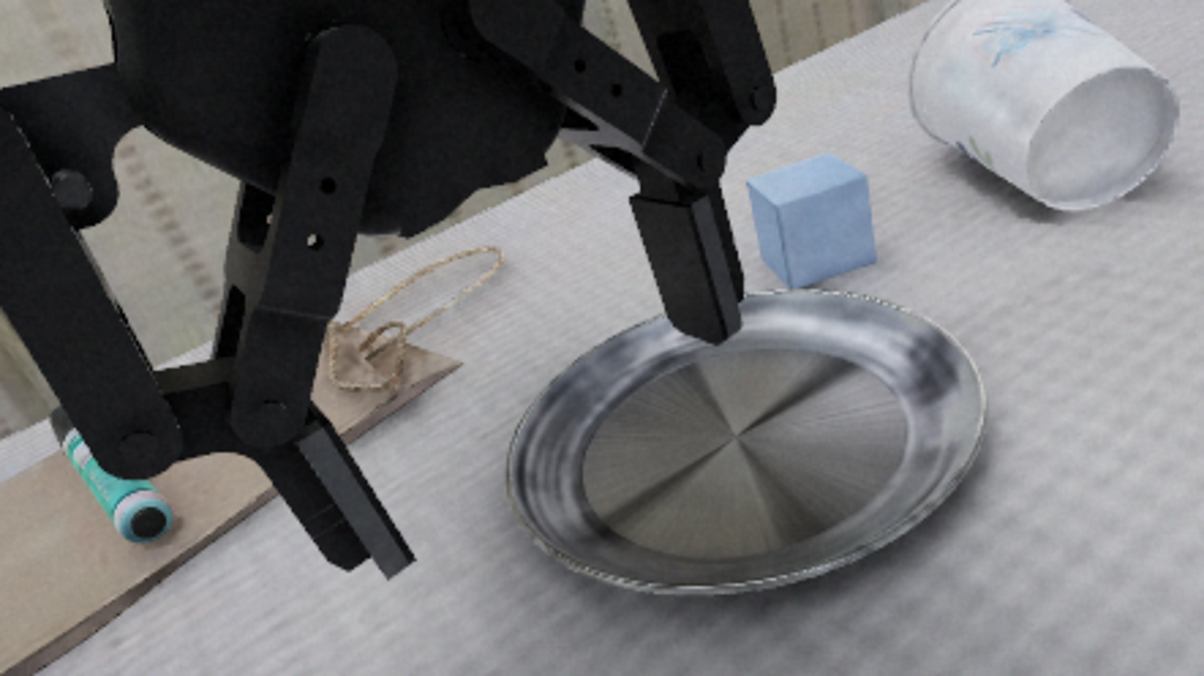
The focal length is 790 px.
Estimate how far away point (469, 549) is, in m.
0.23
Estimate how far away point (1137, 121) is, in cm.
28.2
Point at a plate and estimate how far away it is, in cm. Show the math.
Location: (810, 481)
Endpoints: (510, 502), (983, 384)
Apparent span = √((983 - 510)² + (502 - 384)²) = 487 px
Real span ≈ 13.4 cm
Depth = focal length × real span / apparent span = 790 × 13.4 / 487 = 21.7 cm
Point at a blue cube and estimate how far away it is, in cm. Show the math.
Location: (813, 211)
Endpoints: (796, 163), (833, 277)
Apparent span = √((833 - 796)² + (277 - 163)²) = 120 px
Real span ≈ 4.8 cm
Depth = focal length × real span / apparent span = 790 × 4.8 / 120 = 31.6 cm
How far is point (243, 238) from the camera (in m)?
0.14
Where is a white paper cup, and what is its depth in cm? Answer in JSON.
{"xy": [1047, 110], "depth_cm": 27.1}
